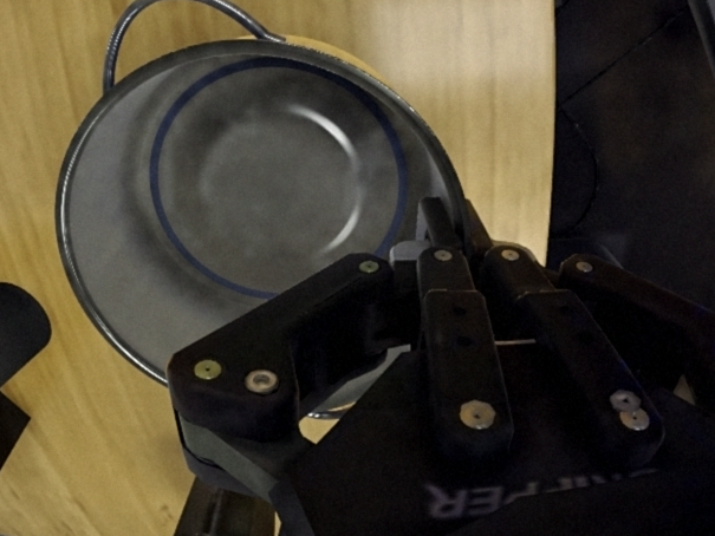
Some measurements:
1. Please report the distance between the lens and the spot at pixel (680, 437). Measure in inches.
roughly 3.0in
2. quick q: the spot at pixel (686, 18) farther from cam than the spot at pixel (474, 276)?
yes
3. Which is the far one, the spot at pixel (260, 368) or the spot at pixel (88, 24)?
the spot at pixel (88, 24)
4. So how far away from us is the spot at pixel (643, 144) in this picture? Measure in inches.
roughly 42.5in
